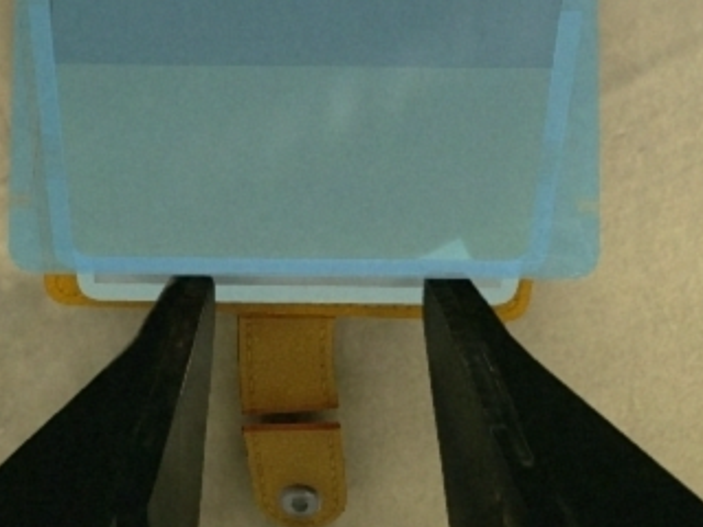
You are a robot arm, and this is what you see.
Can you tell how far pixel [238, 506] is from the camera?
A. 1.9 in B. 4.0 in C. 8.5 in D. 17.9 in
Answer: C. 8.5 in
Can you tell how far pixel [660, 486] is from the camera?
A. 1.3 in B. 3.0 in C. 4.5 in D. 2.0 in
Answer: C. 4.5 in
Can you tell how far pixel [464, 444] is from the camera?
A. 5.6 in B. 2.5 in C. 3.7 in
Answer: A. 5.6 in
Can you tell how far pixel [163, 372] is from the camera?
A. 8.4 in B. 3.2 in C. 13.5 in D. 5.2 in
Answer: D. 5.2 in
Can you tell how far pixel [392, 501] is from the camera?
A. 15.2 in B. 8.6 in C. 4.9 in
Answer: B. 8.6 in
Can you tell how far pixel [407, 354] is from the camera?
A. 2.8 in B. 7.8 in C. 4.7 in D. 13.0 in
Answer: B. 7.8 in
